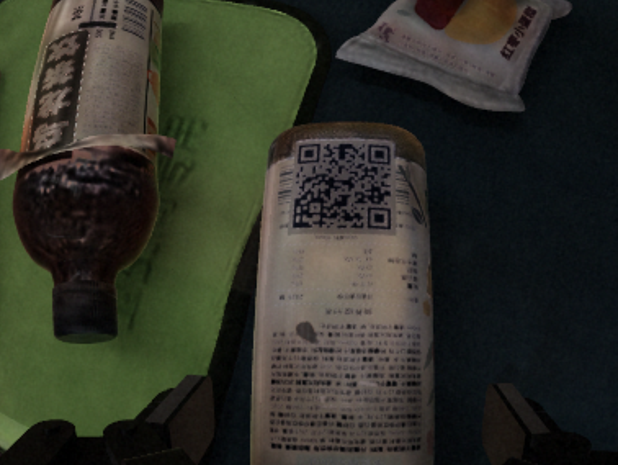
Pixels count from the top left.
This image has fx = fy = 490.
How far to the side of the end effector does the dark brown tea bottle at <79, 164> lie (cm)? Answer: Roughly 10.1 centimetres to the left.
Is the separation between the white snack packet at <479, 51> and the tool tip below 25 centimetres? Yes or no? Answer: Yes
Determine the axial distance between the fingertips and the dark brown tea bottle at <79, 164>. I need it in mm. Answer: 18 millimetres along the approach axis.
